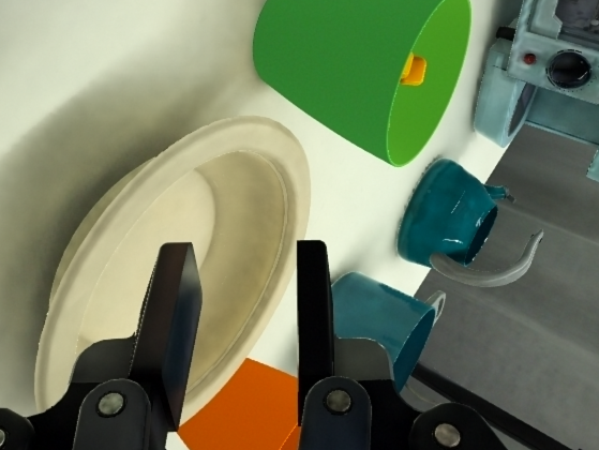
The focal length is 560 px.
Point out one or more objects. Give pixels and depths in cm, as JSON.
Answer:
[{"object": "teal kettle", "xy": [462, 203], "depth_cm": 57.3}, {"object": "green cup", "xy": [335, 43], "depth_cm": 22.5}]

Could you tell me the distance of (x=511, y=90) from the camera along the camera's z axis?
58.9cm

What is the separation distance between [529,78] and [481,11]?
0.299 feet

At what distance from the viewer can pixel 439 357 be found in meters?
0.961

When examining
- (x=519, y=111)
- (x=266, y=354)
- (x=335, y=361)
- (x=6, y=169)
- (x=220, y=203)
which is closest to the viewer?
(x=335, y=361)

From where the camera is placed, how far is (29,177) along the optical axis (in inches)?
7.48

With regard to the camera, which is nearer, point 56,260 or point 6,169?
point 6,169

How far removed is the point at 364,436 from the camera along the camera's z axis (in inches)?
3.70

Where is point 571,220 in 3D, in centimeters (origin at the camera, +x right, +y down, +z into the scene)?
(54.1, -1.0, 111.1)

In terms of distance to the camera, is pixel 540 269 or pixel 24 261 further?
pixel 540 269

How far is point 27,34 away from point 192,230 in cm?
13.0

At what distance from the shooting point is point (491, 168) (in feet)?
3.006

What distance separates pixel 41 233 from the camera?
20.4 cm

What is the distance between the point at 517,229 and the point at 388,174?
2.235ft

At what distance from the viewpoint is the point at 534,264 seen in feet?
3.419

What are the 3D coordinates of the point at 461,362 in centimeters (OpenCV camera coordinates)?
(27.4, 23.3, 95.0)

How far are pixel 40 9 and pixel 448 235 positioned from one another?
475mm

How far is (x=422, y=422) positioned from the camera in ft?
0.312
